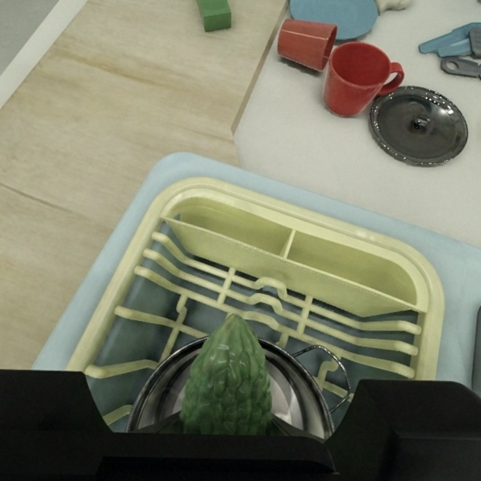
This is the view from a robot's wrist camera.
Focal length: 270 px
From the fingertips, the distance to the blue toy knife at (442, 40) comes to 17.4 inches.
By my estimate, the pot lid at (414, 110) is 11.2 inches from the camera.
The yellow dish rack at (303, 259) sits 6.2 inches from the camera.
The left-right offset of the yellow dish rack with respect to the end effector is 1.8 inches to the right.
